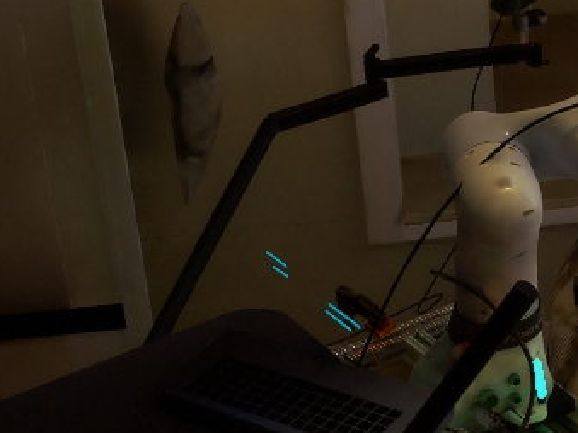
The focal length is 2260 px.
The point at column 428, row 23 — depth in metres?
4.48
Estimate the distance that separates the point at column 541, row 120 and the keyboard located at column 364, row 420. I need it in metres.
0.45
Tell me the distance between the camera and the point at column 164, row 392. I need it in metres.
2.92
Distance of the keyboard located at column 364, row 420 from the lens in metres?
2.83
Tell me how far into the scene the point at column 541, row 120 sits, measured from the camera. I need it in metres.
2.89
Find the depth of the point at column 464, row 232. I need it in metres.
2.93
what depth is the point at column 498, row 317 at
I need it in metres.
2.43
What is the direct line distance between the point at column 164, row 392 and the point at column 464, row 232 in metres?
0.44
